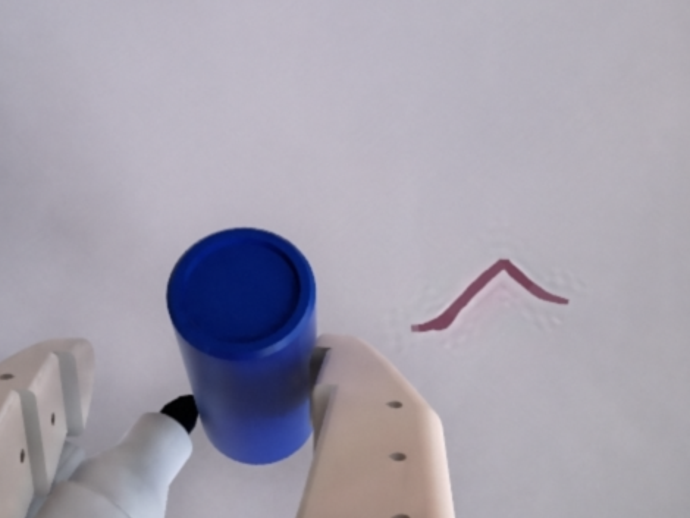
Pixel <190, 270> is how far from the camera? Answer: 0.114 m.
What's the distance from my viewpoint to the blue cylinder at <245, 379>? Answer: 0.114 m.
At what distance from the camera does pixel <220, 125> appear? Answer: 0.202 m.
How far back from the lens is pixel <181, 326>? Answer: 0.110 m.
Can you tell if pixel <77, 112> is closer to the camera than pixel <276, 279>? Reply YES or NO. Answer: NO.
